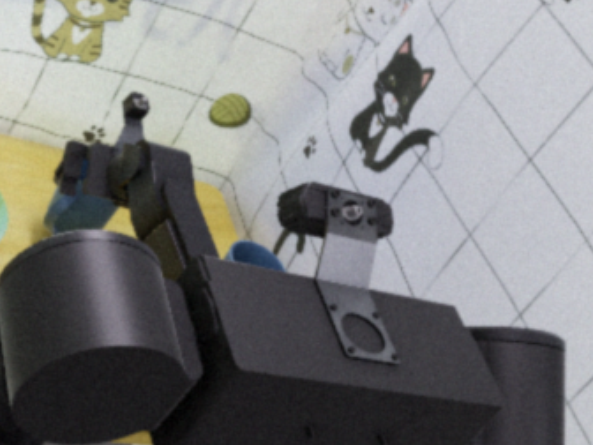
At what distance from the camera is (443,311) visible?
103.5cm

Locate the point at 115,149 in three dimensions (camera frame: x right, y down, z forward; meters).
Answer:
(-0.223, -0.090, 1.530)

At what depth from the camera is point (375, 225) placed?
99.3cm

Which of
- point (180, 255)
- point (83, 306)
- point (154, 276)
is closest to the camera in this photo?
point (83, 306)

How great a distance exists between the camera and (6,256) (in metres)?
1.552

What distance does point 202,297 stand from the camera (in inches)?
34.84

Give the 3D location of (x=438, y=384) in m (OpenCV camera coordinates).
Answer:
(0.110, 0.125, 0.954)

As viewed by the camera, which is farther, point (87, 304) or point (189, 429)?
point (189, 429)

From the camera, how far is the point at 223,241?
1.834m

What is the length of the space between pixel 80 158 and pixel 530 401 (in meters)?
0.714

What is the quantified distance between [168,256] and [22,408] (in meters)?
0.580

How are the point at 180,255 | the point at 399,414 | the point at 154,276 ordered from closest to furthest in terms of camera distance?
the point at 154,276 → the point at 399,414 → the point at 180,255

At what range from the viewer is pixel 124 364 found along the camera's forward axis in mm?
816

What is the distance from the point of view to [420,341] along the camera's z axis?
98.3cm

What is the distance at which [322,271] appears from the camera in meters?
0.962

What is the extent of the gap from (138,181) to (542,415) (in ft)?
1.984

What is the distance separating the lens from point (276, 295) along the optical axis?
921mm

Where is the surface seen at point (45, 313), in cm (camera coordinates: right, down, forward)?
(-16.6, 6.0, 81.6)

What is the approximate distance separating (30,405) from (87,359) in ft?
0.192

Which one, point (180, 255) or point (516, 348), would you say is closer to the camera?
point (516, 348)

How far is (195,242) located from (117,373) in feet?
1.896

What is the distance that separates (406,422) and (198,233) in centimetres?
51.3
